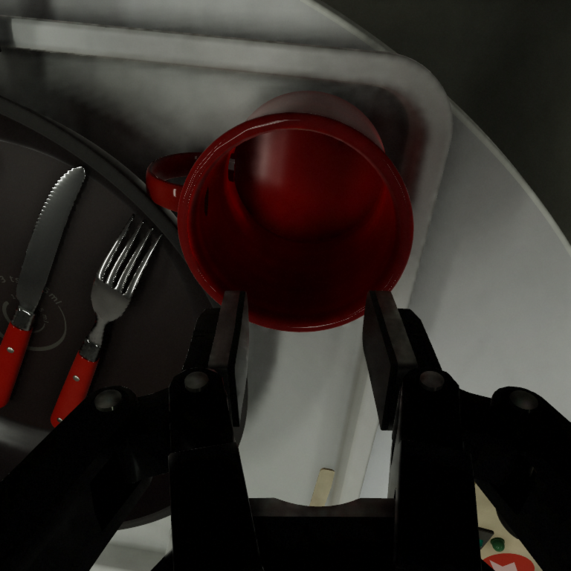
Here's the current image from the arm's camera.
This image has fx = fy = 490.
depth margin the flat beige strip @ (x=319, y=494) over the red cup @ (x=291, y=194) - 12.6 centimetres
the knife @ (x=42, y=259) camera distance - 29.3 centimetres
which farther the spot at (x=95, y=433) or the fork @ (x=82, y=366) - the fork @ (x=82, y=366)
the spot at (x=39, y=222) distance from viewpoint - 28.1 centimetres
